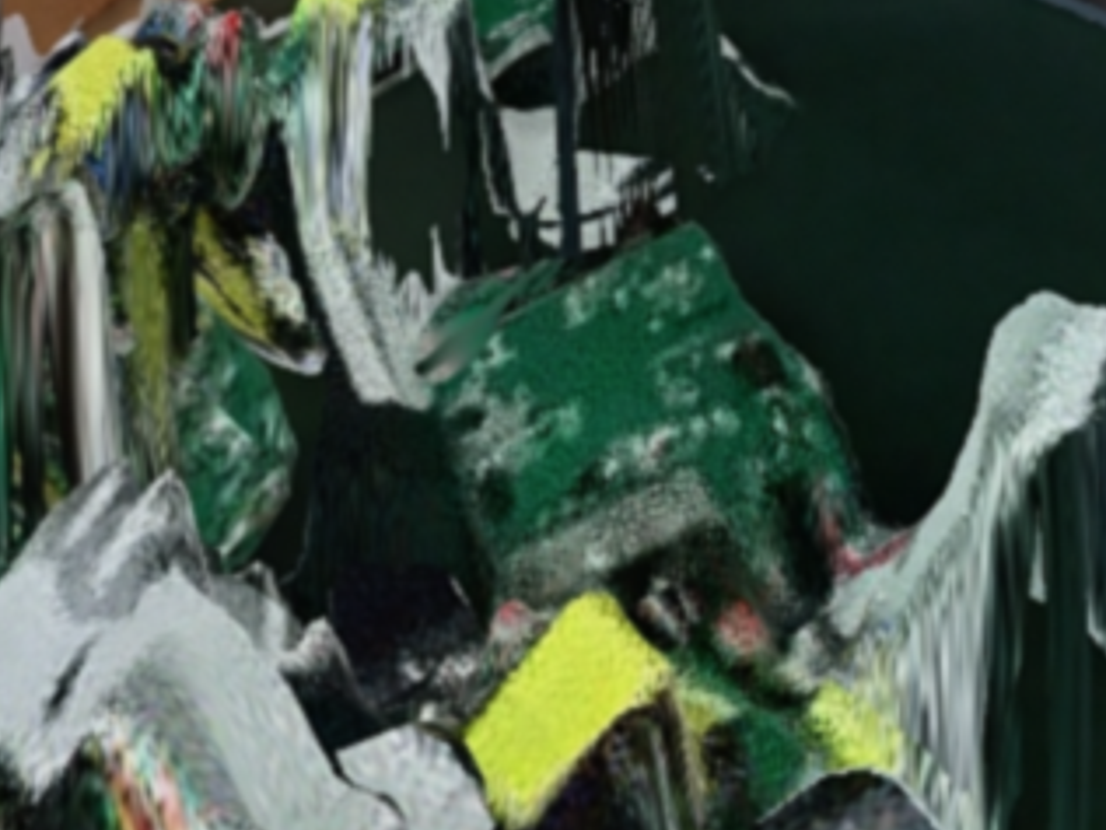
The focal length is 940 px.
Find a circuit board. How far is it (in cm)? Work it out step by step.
Position in the image: (603, 450)
Endpoints: (451, 480), (797, 350)
Apparent span = √((797 − 451)² + (480 − 350)²) = 370 px
Physical span ≈ 5.3 cm
Depth = focal length × physical span ÷ apparent span = 940 × 5.3 ÷ 370 = 13.5 cm
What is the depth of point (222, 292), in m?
0.15
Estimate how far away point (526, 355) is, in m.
0.14
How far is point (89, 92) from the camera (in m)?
0.13
